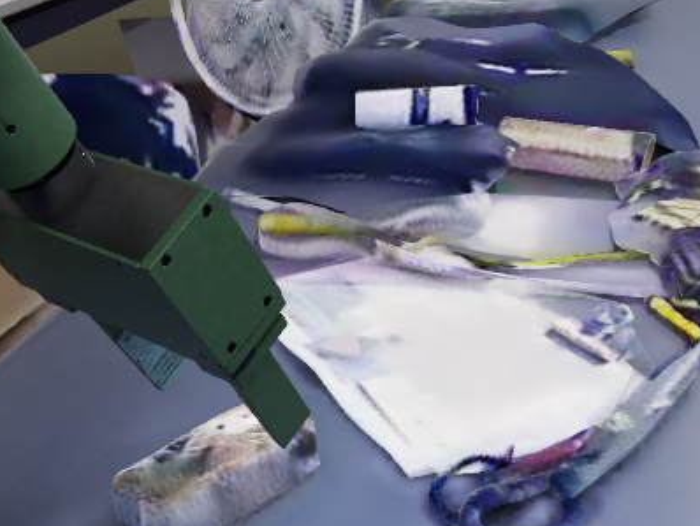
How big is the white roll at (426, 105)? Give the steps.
Real size ≈ 12.6 cm
Edges: (355, 108), (476, 104)
Apparent size = √((476 - 355)² + (108 - 104)²) = 121 px
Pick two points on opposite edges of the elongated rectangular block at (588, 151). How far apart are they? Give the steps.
Real size ≈ 13.4 cm
Edges: (519, 144), (650, 159)
Apparent size = √((650 - 519)² + (159 - 144)²) = 132 px
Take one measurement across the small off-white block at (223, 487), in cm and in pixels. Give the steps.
Real size ≈ 5.9 cm
Edges: (191, 431), (242, 518)
Apparent size = √((242 - 191)² + (518 - 431)²) = 101 px
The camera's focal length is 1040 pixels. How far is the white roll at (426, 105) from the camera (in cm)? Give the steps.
Depth = focal length × real size / apparent size = 1040 × 12.6 / 121 = 108.3 cm
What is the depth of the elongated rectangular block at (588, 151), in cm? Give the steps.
Depth = focal length × real size / apparent size = 1040 × 13.4 / 132 = 105.6 cm
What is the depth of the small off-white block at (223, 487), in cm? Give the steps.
Depth = focal length × real size / apparent size = 1040 × 5.9 / 101 = 60.8 cm
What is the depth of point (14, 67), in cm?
37.9
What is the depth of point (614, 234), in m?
0.93
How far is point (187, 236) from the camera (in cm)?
39.4
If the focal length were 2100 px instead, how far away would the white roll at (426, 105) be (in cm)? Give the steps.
Depth = focal length × real size / apparent size = 2100 × 12.6 / 121 = 218.7 cm
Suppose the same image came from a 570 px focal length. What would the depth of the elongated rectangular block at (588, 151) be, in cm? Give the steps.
Depth = focal length × real size / apparent size = 570 × 13.4 / 132 = 57.9 cm
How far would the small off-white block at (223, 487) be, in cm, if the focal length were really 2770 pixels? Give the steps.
Depth = focal length × real size / apparent size = 2770 × 5.9 / 101 = 161.8 cm
